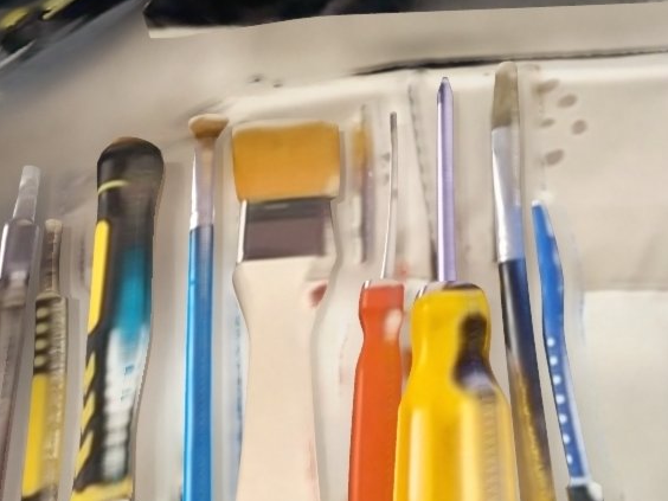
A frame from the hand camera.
Let me check the distance from the spot at [391, 255] to the red screwdriver located at [368, 458]. Report lengths in cm. A rough figure will do.
=> 6 cm
Between the spot at [391, 255] and the spot at [197, 161], which is at greater depth?
=> the spot at [197, 161]
Please report the distance between the lens and the red screwdriver located at [368, 458]. Report lengths in cm. A rough figure will do.
=> 12 cm
How far away does the spot at [463, 470] sit from the point where this was shot? Report lengths in cm. A rough figure will do.
=> 11 cm
